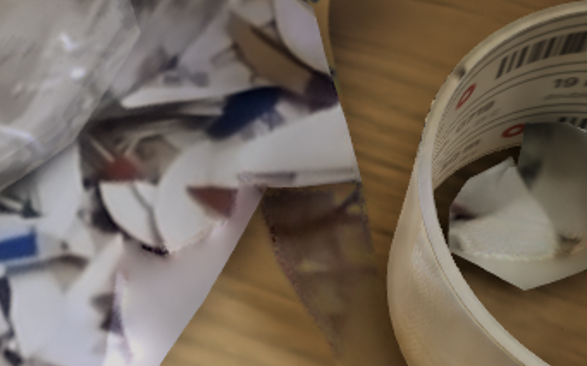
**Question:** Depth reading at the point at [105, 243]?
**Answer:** I'd estimate 236 millimeters.

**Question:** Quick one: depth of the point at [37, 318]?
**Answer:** I'd estimate 225 millimeters.

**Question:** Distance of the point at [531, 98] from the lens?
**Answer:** About 233 millimeters.

